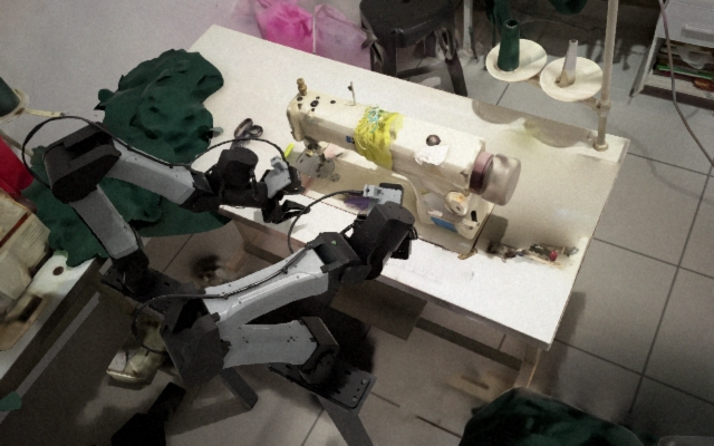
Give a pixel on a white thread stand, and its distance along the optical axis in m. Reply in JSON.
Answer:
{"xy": [538, 57], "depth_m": 1.404}

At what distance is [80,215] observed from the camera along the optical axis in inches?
45.56

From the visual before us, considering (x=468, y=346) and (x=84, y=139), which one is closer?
(x=84, y=139)

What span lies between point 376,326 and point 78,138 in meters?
1.187

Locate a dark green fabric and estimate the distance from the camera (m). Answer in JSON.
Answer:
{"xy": [125, 109], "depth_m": 1.573}

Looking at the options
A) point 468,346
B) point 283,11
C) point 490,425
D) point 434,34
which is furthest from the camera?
point 434,34

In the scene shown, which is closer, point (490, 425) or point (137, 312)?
point (137, 312)

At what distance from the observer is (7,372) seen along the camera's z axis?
52.07 inches

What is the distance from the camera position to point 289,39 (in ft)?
8.142

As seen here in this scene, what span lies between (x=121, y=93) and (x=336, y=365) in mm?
971

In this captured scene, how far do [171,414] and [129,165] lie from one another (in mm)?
1179

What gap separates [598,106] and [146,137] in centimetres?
106.7

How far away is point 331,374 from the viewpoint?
3.864 ft

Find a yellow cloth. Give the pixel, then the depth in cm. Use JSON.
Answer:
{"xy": [375, 153], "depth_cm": 126.2}

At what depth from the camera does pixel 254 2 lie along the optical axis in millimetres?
2507

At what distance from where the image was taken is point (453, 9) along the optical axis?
2.335 m

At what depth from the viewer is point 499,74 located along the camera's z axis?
140.3 cm

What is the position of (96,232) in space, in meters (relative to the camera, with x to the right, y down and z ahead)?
(-0.492, 0.018, 1.176)

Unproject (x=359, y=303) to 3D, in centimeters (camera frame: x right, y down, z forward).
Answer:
(0.9, 26.8, 206.4)

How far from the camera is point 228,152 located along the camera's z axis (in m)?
1.225
